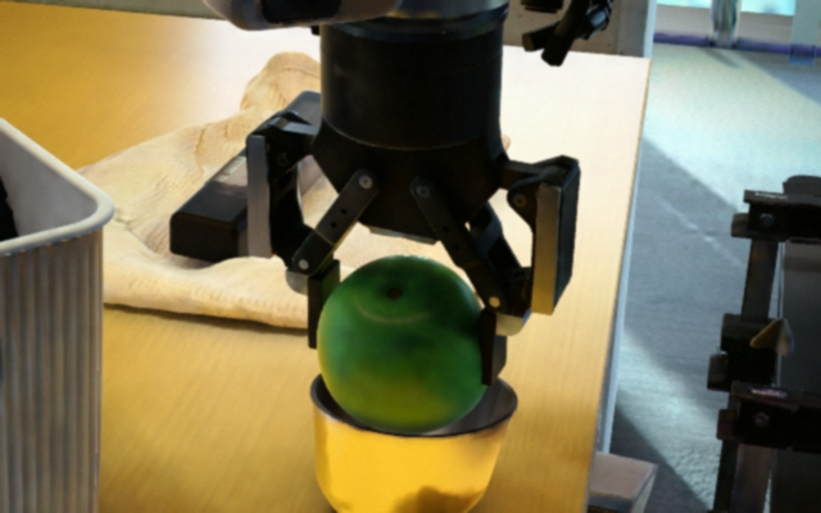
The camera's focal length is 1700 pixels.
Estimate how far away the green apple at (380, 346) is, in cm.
75.0
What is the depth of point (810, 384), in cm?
92.1
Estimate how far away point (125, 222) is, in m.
1.032
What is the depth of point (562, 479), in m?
0.820
